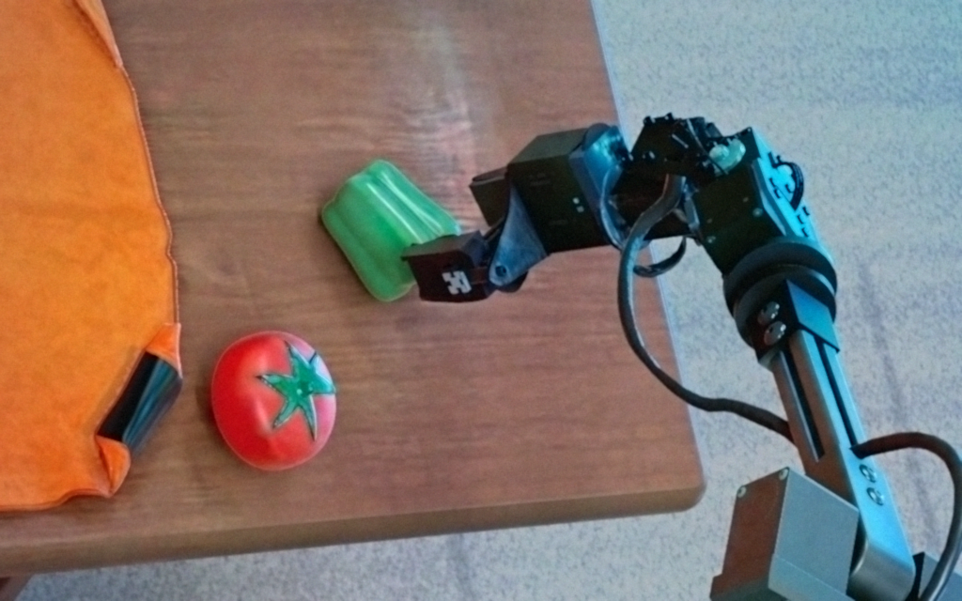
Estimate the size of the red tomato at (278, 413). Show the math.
Actual span: about 5.8 cm
Endpoints: (247, 337), (299, 462)
Apparent span = sqrt((299 - 247)^2 + (462 - 337)^2) = 135 px
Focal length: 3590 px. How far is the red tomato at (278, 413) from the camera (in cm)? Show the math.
Depth = focal length * actual span / apparent span = 3590 * 5.8 / 135 = 154.2 cm
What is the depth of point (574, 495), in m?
1.672
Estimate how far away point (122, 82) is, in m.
1.577
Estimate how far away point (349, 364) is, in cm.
161.4
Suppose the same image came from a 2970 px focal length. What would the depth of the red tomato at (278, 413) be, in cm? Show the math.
Depth = focal length * actual span / apparent span = 2970 * 5.8 / 135 = 127.6 cm
